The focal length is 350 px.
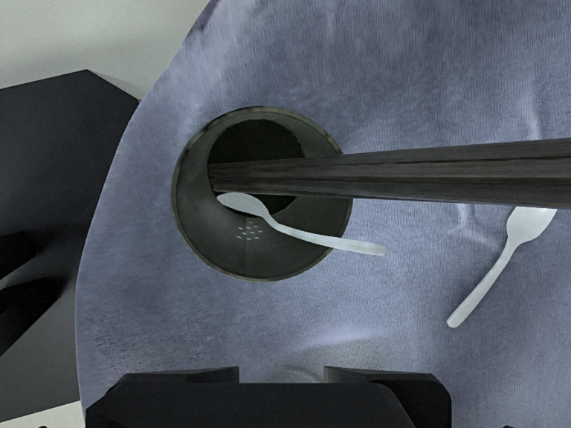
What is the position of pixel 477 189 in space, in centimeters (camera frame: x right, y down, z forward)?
(6.5, -0.8, 11.8)

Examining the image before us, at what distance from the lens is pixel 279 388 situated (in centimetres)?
8.2

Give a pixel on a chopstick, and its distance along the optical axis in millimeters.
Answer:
(443, 169), 123 millimeters

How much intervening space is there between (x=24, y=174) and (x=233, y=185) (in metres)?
0.551

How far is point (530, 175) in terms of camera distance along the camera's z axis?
10.3cm

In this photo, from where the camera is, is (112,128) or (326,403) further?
(112,128)

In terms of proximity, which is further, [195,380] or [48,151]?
[48,151]

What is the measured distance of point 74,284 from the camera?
0.657m

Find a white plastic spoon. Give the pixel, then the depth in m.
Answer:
(526, 220), 0.304 m

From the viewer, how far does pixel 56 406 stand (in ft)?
2.366

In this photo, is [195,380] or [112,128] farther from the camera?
[112,128]

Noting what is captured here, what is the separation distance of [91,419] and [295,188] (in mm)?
134

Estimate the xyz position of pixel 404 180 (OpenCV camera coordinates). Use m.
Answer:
(0.047, -0.013, 0.138)

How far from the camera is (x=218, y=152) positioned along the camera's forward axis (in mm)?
258

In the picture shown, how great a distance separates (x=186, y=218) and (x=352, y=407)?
12.7 cm

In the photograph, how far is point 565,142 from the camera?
98 mm

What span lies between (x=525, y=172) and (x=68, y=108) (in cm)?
66.0

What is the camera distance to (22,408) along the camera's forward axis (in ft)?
2.340

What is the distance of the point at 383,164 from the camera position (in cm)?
14.2
